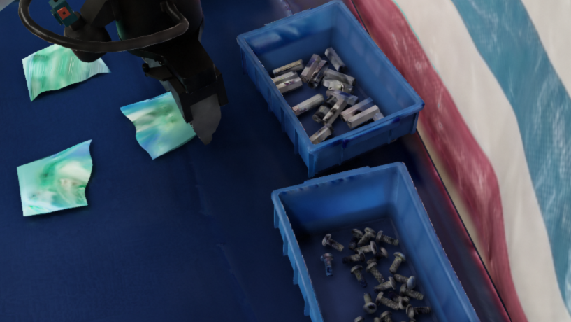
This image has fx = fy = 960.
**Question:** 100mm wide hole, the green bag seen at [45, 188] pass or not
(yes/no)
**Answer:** Yes.

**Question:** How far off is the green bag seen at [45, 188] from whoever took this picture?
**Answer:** Roughly 777mm.

